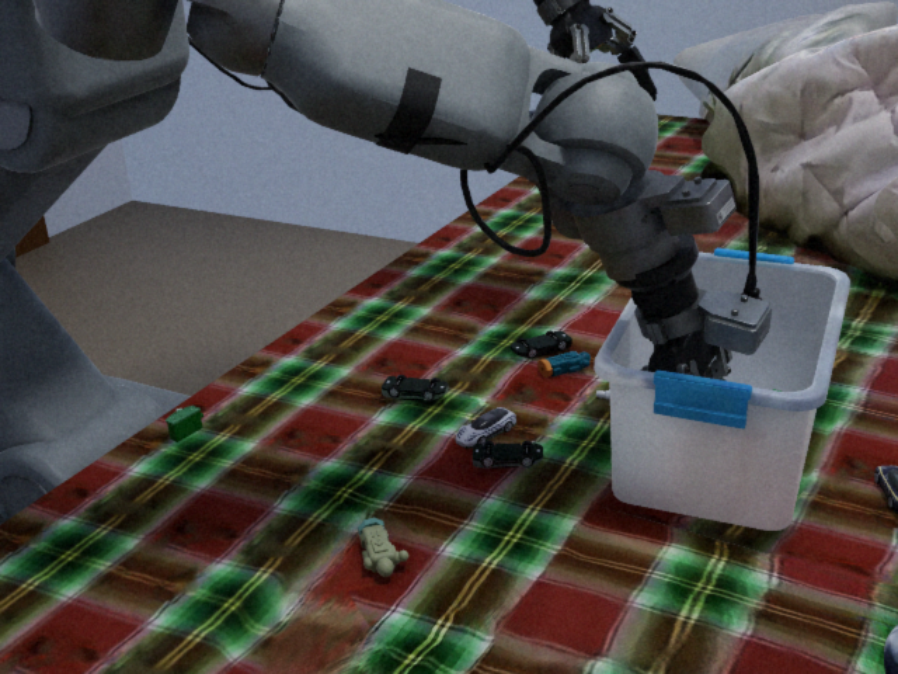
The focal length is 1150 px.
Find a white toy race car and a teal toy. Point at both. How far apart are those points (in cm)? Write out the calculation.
White toy race car: at (504, 423), depth ≈ 105.6 cm
Teal toy: at (550, 367), depth ≈ 114.4 cm
Gap in the image plane ≈ 7.1 cm
Depth gap = 114.4 − 105.6 = 8.8 cm
Straight-line distance = √(gap in the image plane² + depth gap²) = √(7.1² + 8.8²) = 11.3 cm
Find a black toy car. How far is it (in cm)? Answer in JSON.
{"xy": [560, 339], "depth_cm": 118.8}
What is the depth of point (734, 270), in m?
1.072
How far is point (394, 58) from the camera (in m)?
0.784
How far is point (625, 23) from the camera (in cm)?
119.6
